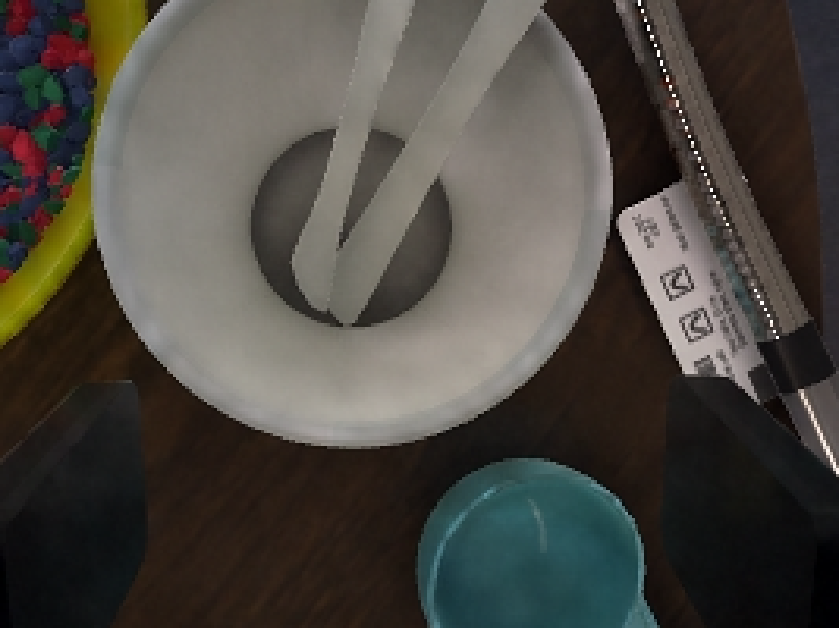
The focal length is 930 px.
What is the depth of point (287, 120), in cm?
24.1
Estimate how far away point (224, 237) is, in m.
0.231
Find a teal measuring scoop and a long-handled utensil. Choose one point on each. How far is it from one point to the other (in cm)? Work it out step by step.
Teal measuring scoop: pixel (501, 576), depth ~ 27.2 cm
Long-handled utensil: pixel (714, 265), depth ~ 26.8 cm
Offset in the image plane ~ 10.9 cm
Depth offset = 27.2 - 26.8 = 0.4 cm
Total distance = sqrt(offset in the image plane**2 + depth offset**2) = sqrt(10.9**2 + 0.4**2) = 10.9 cm
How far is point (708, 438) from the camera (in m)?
0.091
